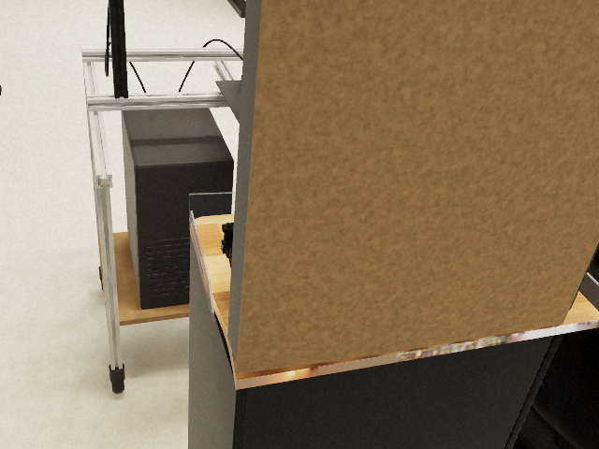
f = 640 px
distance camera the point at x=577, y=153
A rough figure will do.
0.53 m
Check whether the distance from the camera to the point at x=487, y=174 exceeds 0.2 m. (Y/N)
Y
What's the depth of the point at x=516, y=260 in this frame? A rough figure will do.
0.58 m
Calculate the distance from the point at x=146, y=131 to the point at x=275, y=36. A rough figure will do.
0.74 m
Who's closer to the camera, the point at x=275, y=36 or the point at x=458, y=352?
the point at x=275, y=36
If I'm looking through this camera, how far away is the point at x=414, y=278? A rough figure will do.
0.55 m
